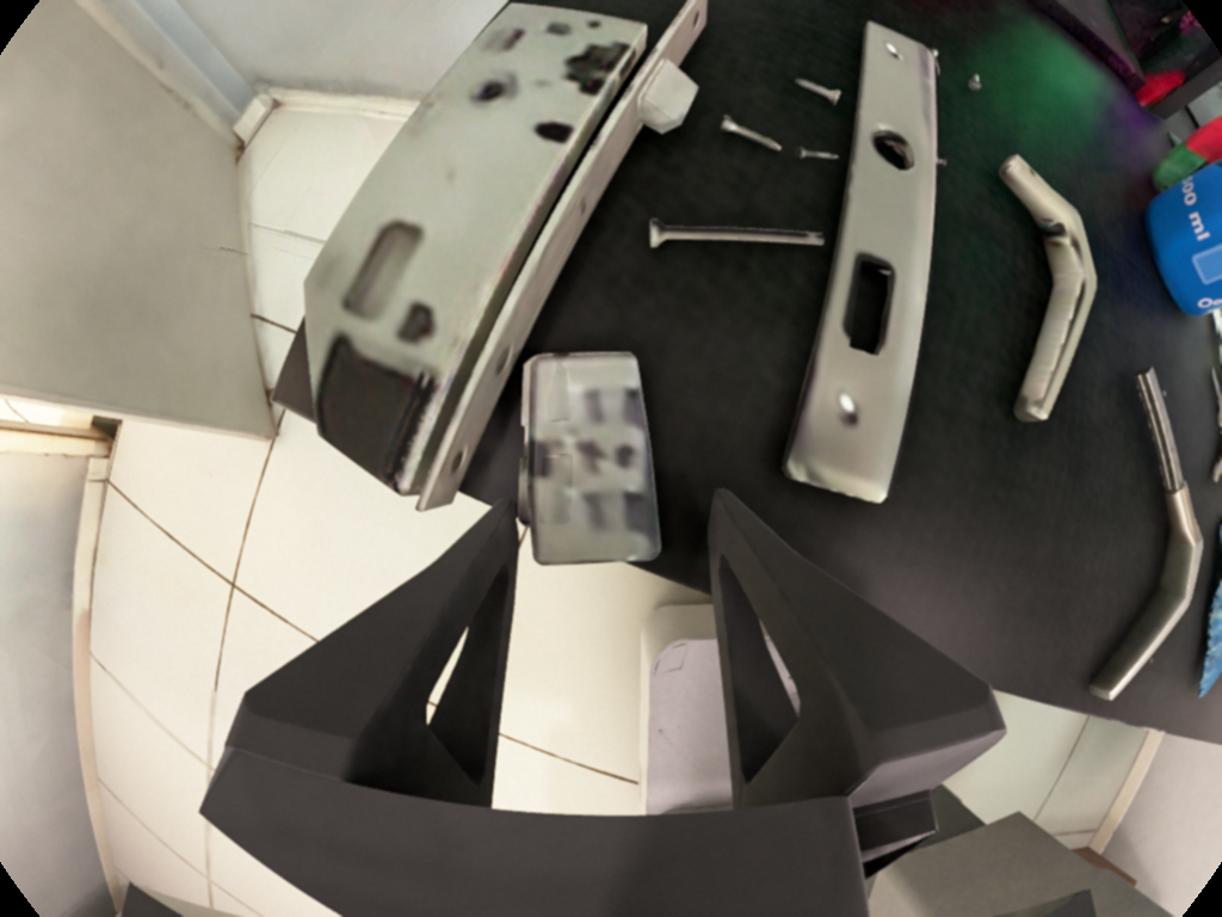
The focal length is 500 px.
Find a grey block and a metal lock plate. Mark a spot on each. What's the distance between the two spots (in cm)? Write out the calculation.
Grey block: at (568, 411), depth ~ 10.9 cm
Metal lock plate: at (845, 401), depth ~ 11.7 cm
Offset in the image plane ~ 6.8 cm
Depth offset = 11.7 - 10.9 = 0.8 cm
Total distance = sqrt(offset in the image plane**2 + depth offset**2) = sqrt(6.8**2 + 0.8**2) = 6.8 cm
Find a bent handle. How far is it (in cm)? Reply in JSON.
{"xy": [1053, 349], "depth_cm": 11.5}
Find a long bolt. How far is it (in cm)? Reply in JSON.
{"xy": [667, 233], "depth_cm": 12.1}
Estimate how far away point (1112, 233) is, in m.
0.13
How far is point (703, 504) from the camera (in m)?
0.12
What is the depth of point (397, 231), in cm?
11.0
